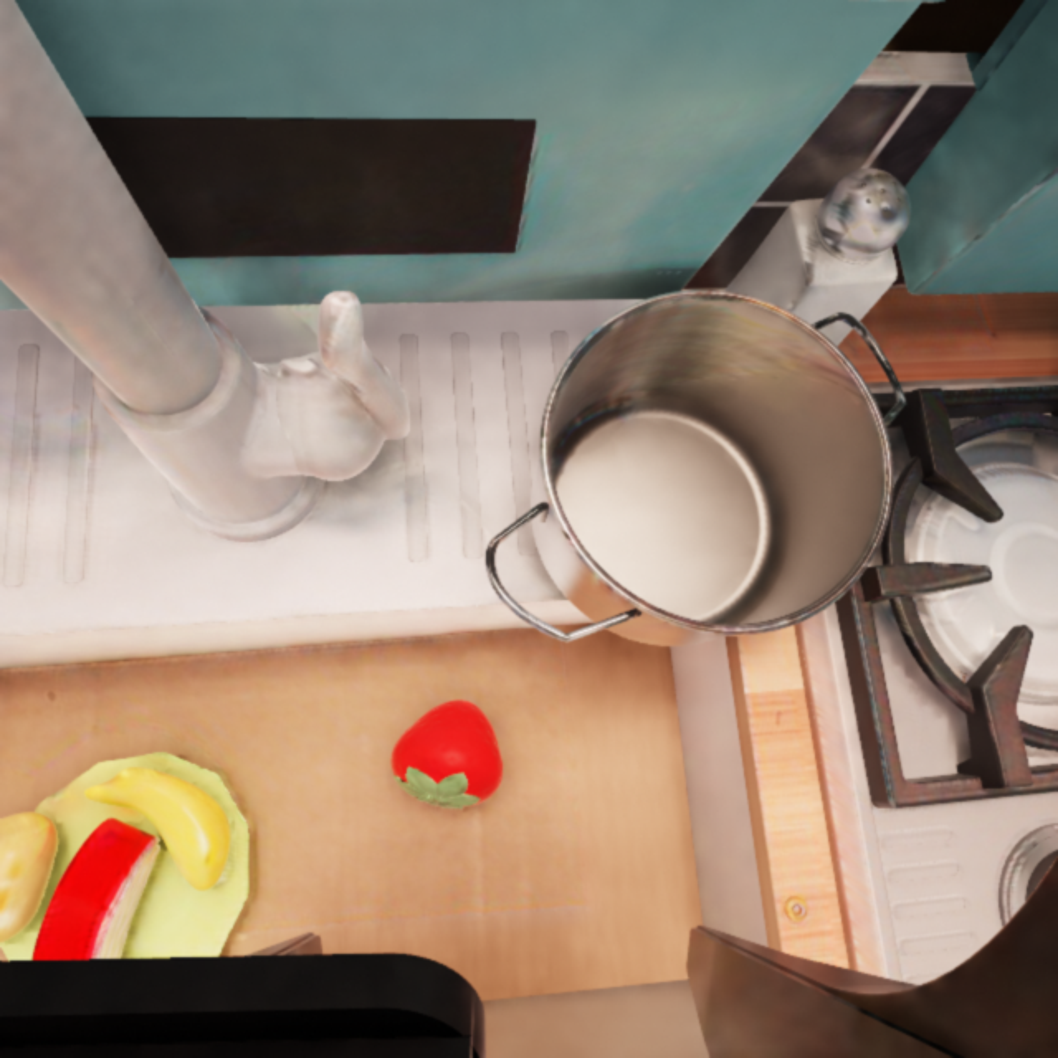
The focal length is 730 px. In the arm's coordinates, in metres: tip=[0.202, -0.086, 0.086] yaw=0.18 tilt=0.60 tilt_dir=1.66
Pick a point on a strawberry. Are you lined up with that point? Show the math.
Strawberry: at (425, 754)
Where the gripper would land if lowered straight down: (482, 824)
Gap right in the picture ≈ -0.022 m
Gap up in the picture ≈ 0.030 m
Picture right, in the arm's axes = (cos(yaw), sin(yaw)) = (cos(0.18), sin(0.18)) = (0.984, 0.179)
Picture up, in the arm's axes = (-sin(yaw), cos(yaw)) = (-0.179, 0.984)
Move = gap right * picture right + gap up * picture up = -0.022 * (0.984, 0.179) + 0.030 * (-0.179, 0.984) = (-0.027, 0.026) m
New position = tip + move = (0.202, -0.086) + (-0.027, 0.026) = (0.175, -0.060) m
Length of the move = sqrt((-0.027)^2 + 0.026^2) = 0.037 m
Lined up (within 0.02 m)? 0.037 >= 0.02, so no
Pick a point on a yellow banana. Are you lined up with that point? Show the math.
Yellow banana: at (152, 794)
Where the gripper would land if lowered straight down: (482, 824)
Gap right in the picture ≈ -0.127 m
Gap up in the picture ≈ 0.016 m
Picture right, in the arm's axes = (cos(yaw), sin(yaw)) = (cos(0.18), sin(0.18)) = (0.984, 0.179)
Picture up, in the arm's axes = (-sin(yaw), cos(yaw)) = (-0.179, 0.984)
Move = gap right * picture right + gap up * picture up = -0.127 * (0.984, 0.179) + 0.016 * (-0.179, 0.984) = (-0.128, -0.007) m
New position = tip + move = (0.202, -0.086) + (-0.128, -0.007) = (0.074, -0.093) m
Length of the move = sqrt((-0.128)^2 + (-0.007)^2) = 0.128 m
Lined up (within 0.02 m)? 0.128 >= 0.02, so no
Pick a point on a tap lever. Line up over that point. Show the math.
Tap lever: at (328, 419)
Where the gripper would land if lowered straight down: (482, 824)
Gap right in the picture ≈ -0.045 m
Gap up in the picture ≈ 0.121 m
Picture right, in the arm's axes = (cos(yaw), sin(yaw)) = (cos(0.18), sin(0.18)) = (0.984, 0.179)
Picture up, in the arm's axes = (-sin(yaw), cos(yaw)) = (-0.179, 0.984)
Move = gap right * picture right + gap up * picture up = -0.045 * (0.984, 0.179) + 0.121 * (-0.179, 0.984) = (-0.066, 0.111) m
New position = tip + move = (0.202, -0.086) + (-0.066, 0.111) = (0.136, 0.025) m
Length of the move = sqrt((-0.066)^2 + 0.111^2) = 0.129 m
Lined up to begin with (within 0.02 m)? 0.129 >= 0.02, so no
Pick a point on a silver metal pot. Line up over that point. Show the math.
Silver metal pot: at (676, 428)
Where the gripper would land if lowered straight down: (482, 824)
Gap right in the picture ≈ 0.066 m
Gap up in the picture ≈ 0.143 m
Picture right, in the arm's axes = (cos(yaw), sin(yaw)) = (cos(0.18), sin(0.18)) = (0.984, 0.179)
Picture up, in the arm's axes = (-sin(yaw), cos(yaw)) = (-0.179, 0.984)
Move = gap right * picture right + gap up * picture up = 0.066 * (0.984, 0.179) + 0.143 * (-0.179, 0.984) = (0.039, 0.153) m
New position = tip + move = (0.202, -0.086) + (0.039, 0.153) = (0.241, 0.067) m
Length of the move = sqrt(0.039^2 + 0.153^2) = 0.158 m
Lined up to begin with (within 0.02 m)? 0.158 >= 0.02, so no
